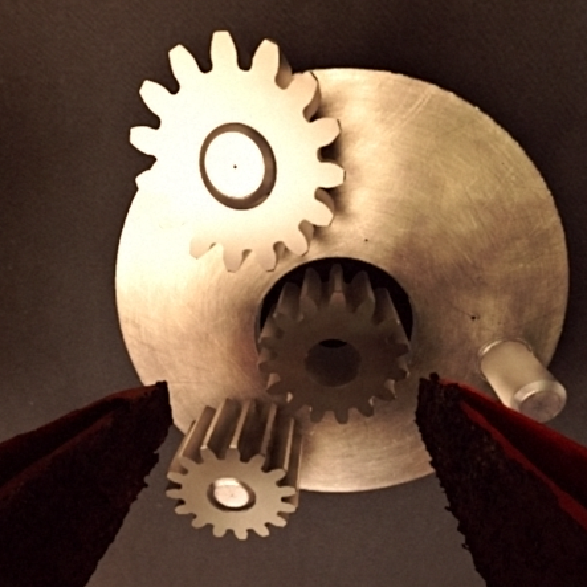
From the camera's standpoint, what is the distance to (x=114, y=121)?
114mm

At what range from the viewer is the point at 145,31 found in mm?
107

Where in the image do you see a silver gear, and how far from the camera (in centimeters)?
(176, 150), 8.2 centimeters

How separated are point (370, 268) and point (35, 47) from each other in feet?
0.333

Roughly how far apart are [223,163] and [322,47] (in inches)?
1.78

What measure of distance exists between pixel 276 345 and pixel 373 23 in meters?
0.080

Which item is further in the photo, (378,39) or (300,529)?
(300,529)

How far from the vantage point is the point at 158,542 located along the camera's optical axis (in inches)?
6.75

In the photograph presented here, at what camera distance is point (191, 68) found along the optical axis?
3.04 inches

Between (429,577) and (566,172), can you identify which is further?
(429,577)

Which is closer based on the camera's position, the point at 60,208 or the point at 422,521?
the point at 60,208

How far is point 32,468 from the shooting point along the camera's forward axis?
0.158ft

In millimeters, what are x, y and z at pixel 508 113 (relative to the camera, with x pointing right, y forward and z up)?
(55, 103, 43)

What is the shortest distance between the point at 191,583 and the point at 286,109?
221mm

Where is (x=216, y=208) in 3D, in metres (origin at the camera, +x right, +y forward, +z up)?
(-0.015, 0.084, 0.016)

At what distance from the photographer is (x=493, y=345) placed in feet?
0.369

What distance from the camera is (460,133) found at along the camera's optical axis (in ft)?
0.323

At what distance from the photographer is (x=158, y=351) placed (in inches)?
4.98

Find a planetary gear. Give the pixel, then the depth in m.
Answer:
[371,327], 0.098 m
